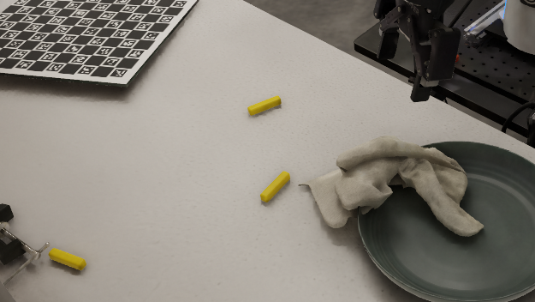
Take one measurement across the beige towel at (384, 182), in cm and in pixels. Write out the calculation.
True span ≈ 20.2 cm
Edge pixels: (313, 178), (466, 188)
Span in pixels = √((466 - 313)² + (188 - 178)²) = 153 px
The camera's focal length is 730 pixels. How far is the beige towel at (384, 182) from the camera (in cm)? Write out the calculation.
Depth = focal length × true span / span in pixels = 730 × 20.2 / 153 = 96.4 cm
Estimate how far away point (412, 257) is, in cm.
85.6
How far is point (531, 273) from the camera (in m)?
0.820
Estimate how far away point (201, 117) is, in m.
1.110
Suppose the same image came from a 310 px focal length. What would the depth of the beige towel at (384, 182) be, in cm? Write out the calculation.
Depth = focal length × true span / span in pixels = 310 × 20.2 / 153 = 40.9 cm
